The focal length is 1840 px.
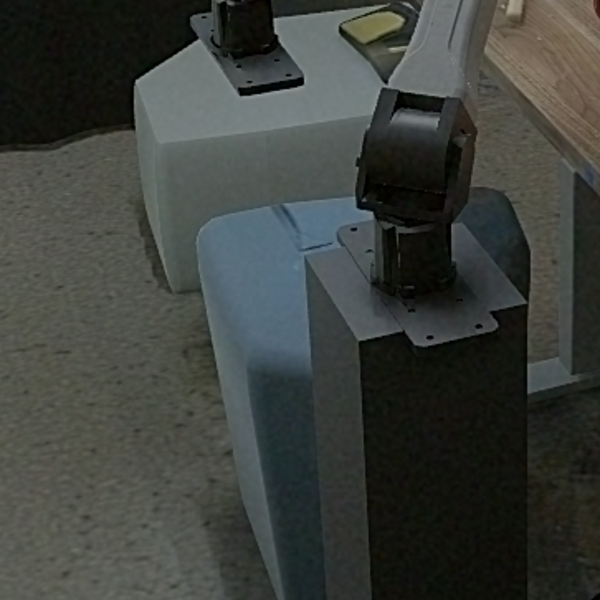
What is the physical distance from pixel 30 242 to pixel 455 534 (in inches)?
75.99

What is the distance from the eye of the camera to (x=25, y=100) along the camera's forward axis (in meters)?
3.579

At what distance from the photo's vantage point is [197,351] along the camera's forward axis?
9.835ft

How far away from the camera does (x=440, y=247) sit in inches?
56.56

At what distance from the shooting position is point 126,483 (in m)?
2.712

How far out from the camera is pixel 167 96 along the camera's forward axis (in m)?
3.150

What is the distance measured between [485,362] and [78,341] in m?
1.673

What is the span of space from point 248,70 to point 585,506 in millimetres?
1028

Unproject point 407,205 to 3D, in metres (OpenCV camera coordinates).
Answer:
(0.084, -0.073, 1.435)

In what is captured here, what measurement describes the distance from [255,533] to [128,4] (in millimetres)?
1365

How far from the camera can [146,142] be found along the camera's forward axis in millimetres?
3119

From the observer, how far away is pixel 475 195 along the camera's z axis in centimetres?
244.8

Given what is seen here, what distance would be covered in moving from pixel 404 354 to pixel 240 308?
840 mm

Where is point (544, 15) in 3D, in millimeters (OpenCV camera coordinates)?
(257, -299, 1911)

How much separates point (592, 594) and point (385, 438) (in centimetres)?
106.8

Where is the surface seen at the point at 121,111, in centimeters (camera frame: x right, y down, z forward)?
(-35.5, -37.4, 366.7)

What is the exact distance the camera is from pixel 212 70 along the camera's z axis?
127.31 inches

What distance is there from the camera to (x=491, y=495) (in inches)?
59.87
